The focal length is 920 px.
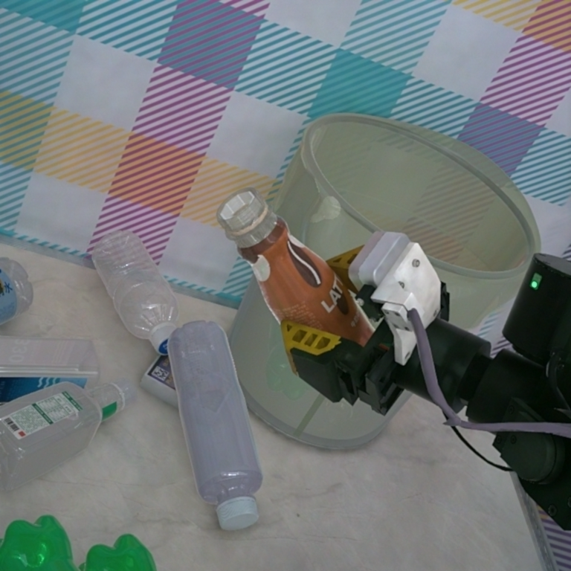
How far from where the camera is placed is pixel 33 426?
79.4 cm

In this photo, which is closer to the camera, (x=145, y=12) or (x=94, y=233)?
(x=145, y=12)

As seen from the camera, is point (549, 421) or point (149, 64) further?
point (149, 64)

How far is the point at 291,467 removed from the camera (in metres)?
0.969

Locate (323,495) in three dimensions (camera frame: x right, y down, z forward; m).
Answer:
(0.039, 0.218, 0.957)

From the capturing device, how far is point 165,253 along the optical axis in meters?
1.128

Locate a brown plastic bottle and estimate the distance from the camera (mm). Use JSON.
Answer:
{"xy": [261, 241], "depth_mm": 650}

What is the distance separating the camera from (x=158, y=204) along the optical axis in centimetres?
108.5

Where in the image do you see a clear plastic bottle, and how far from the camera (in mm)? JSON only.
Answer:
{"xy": [146, 302], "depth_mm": 984}

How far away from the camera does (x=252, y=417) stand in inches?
39.45

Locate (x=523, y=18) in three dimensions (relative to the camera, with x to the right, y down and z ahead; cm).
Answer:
(25.2, -28.3, 97.7)

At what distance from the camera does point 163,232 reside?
1.109 metres

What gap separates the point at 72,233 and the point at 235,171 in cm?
21.1

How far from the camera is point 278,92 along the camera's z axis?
1.009 m

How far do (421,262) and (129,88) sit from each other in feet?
1.647

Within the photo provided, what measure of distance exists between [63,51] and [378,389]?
541 mm

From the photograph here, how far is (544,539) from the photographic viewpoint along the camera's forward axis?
3.686 feet

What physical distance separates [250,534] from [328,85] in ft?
1.583

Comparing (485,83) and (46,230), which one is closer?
(485,83)
